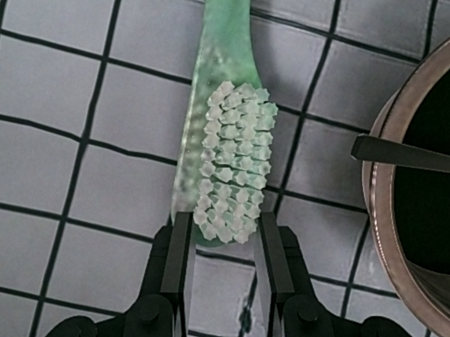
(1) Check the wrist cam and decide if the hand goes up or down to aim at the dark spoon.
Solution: up
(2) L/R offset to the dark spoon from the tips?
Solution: 3.0 in to the right
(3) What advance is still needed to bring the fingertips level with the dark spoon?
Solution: 0.3 in
